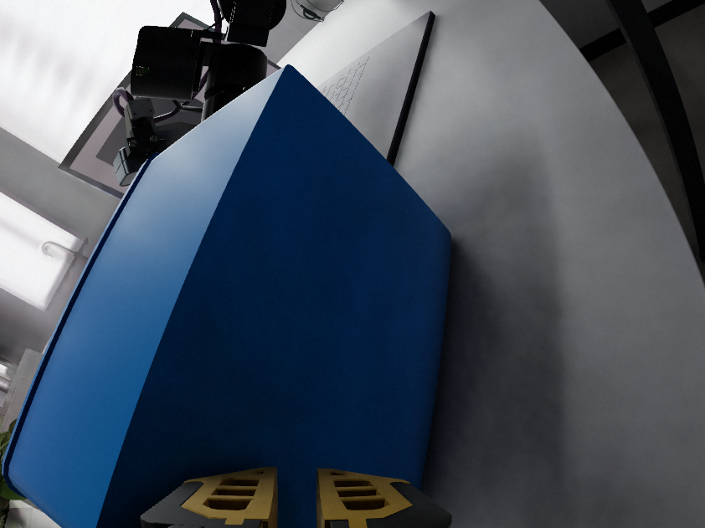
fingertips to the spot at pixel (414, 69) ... Right 128 millimeters, then up 264 millimeters, then forward 333 millimeters
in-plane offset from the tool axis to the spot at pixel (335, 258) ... Right 17 millimeters, then up 73 millimeters
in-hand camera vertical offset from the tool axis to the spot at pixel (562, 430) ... Up 3 millimeters
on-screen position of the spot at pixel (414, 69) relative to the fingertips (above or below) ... Above
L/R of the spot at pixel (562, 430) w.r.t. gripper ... Right
